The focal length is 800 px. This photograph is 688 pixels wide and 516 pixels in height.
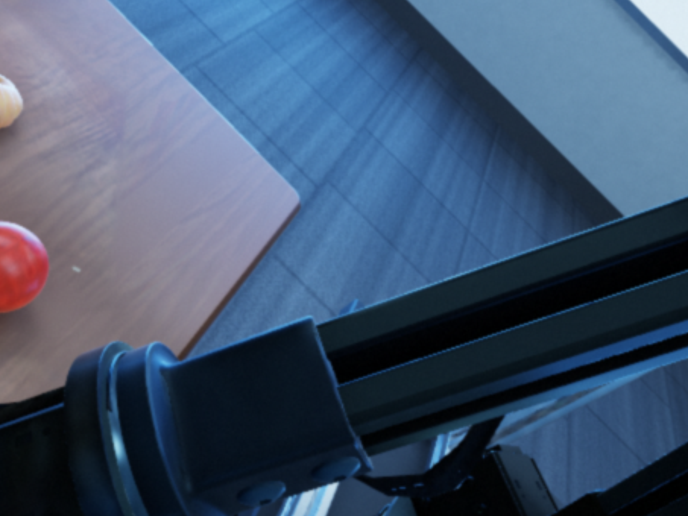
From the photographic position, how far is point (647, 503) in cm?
29.7

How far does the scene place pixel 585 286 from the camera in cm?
14.8

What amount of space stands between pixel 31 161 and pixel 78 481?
1.213 ft

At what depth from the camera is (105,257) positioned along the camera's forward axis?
0.451m

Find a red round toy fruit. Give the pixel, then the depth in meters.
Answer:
(2, 252), 0.340 meters

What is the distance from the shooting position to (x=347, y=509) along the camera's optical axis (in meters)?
0.533

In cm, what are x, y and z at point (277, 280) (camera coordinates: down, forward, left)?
(5.1, 186.3, 16.4)

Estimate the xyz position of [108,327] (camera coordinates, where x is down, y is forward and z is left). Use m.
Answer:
(0.038, 0.422, 0.130)

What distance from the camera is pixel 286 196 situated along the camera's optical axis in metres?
0.646

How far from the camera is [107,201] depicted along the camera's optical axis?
48.1 centimetres

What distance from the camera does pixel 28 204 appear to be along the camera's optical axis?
42.9 cm

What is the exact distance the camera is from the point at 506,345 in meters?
0.139

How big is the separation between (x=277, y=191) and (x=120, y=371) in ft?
1.660
